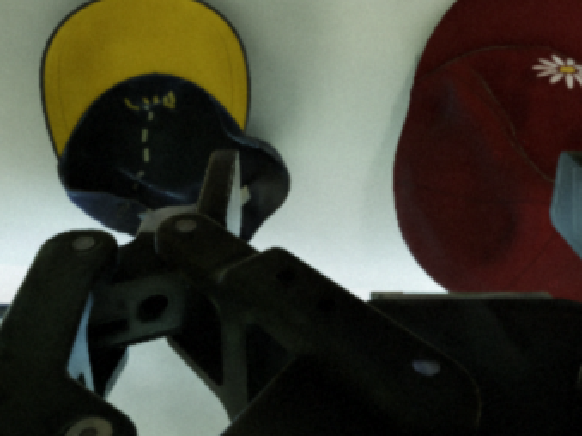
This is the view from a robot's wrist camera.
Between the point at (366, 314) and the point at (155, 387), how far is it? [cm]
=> About 57 centimetres
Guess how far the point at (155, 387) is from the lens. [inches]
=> About 24 inches
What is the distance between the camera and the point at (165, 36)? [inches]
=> About 18 inches
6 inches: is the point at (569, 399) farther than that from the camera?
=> No
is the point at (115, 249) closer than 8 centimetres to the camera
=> No
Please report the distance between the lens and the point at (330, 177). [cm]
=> About 60 centimetres
